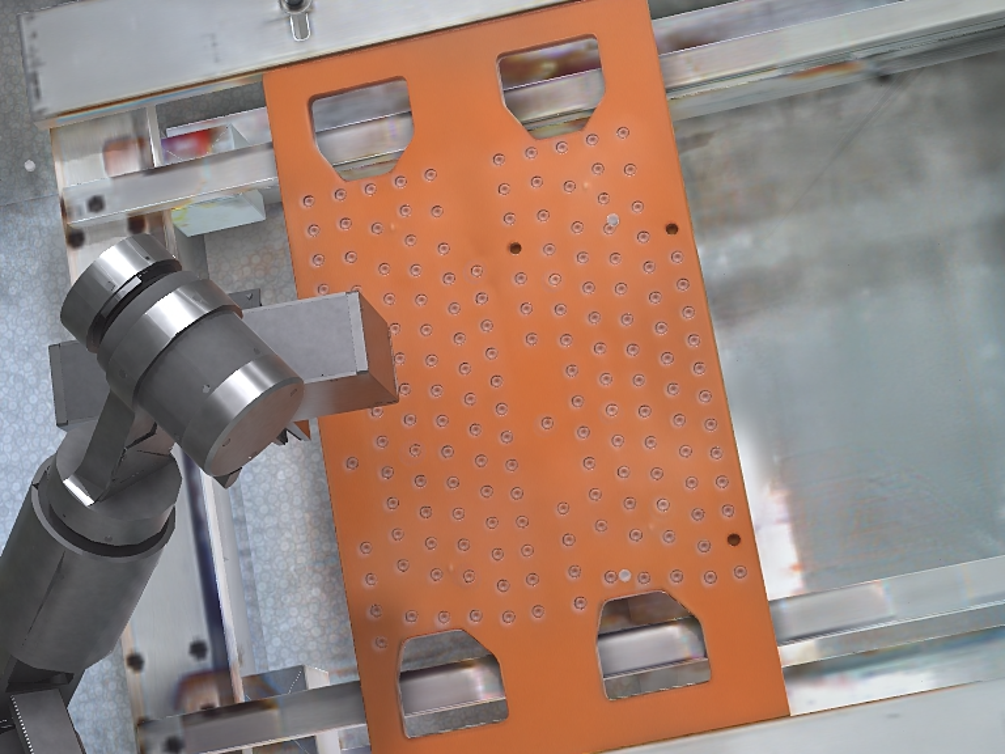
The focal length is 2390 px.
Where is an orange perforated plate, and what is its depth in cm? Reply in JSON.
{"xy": [539, 356], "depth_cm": 141.3}
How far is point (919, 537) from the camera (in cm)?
151.8
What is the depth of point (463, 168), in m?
1.443
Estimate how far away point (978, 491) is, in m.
1.517
